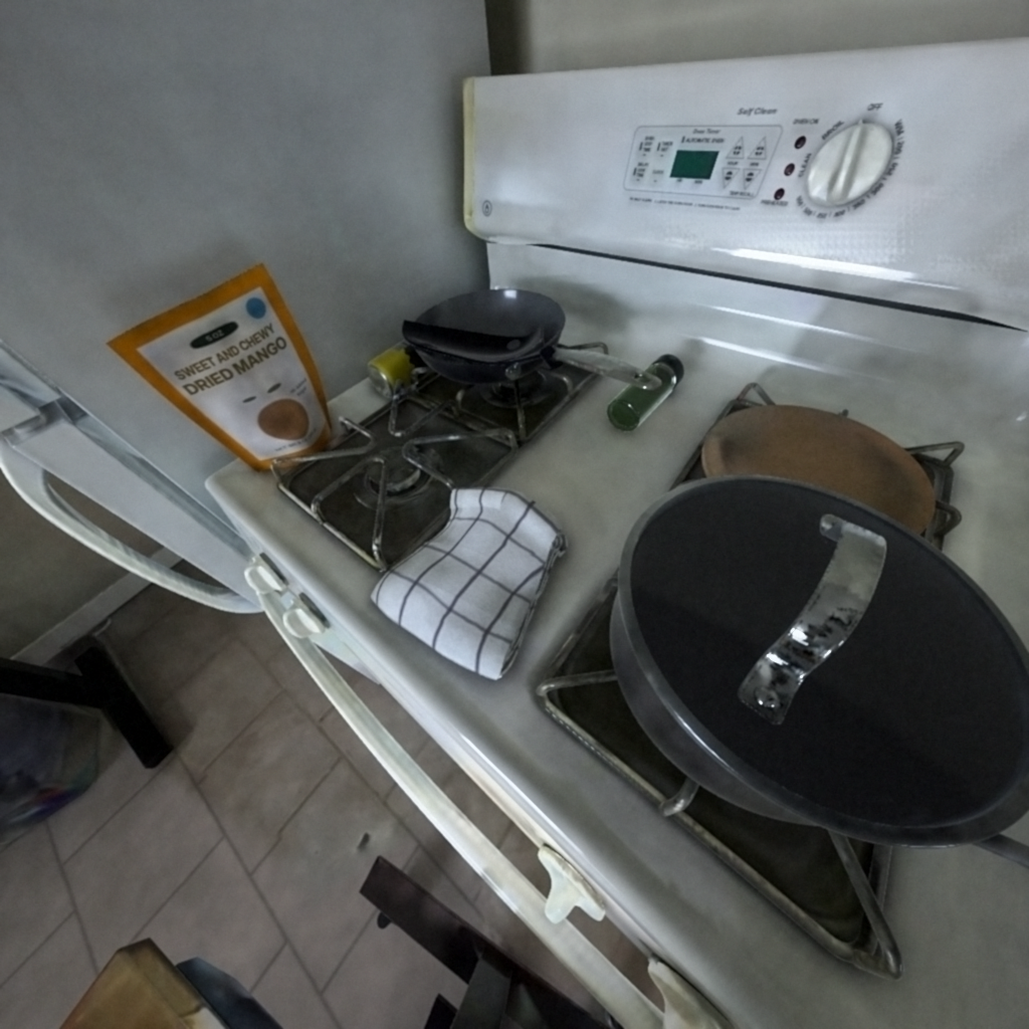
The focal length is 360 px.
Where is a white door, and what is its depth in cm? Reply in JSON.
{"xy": [80, 446], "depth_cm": 37.5}
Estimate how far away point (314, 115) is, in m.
0.400
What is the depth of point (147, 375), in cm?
31.6
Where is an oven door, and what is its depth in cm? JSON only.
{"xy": [494, 872], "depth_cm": 31.3}
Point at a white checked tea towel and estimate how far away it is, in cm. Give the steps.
Pixel: (500, 561)
Endpoints: (429, 646), (531, 498)
Span in pixels = sqrt((531 - 429)**2 + (646 - 498)**2) = 180 px
True span ~ 14.8 cm
Distance from the camera = focal length * true span / span in pixels = 360 * 14.8 / 180 = 29.6 cm
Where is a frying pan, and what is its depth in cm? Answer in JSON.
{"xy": [504, 312], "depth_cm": 55.0}
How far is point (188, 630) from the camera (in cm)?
133.2
